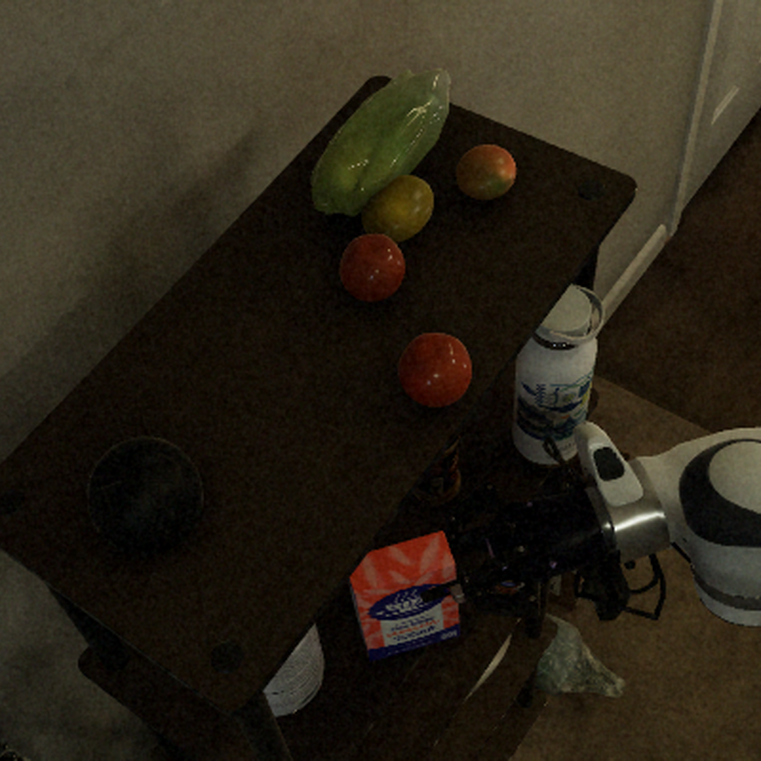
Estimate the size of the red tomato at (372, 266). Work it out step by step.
Actual size ≈ 5.7 cm
Endpoints: (372, 234), (372, 302)
Apparent size = 302 - 234 = 68 px
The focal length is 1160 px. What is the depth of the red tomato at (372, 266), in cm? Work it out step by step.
Depth = focal length · actual size / apparent size = 1160 · 5.7 / 68 = 97.2 cm
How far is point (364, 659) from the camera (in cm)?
118.7
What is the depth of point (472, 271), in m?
1.010
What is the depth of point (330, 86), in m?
1.332
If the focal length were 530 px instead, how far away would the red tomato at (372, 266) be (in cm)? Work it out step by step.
Depth = focal length · actual size / apparent size = 530 · 5.7 / 68 = 44.4 cm
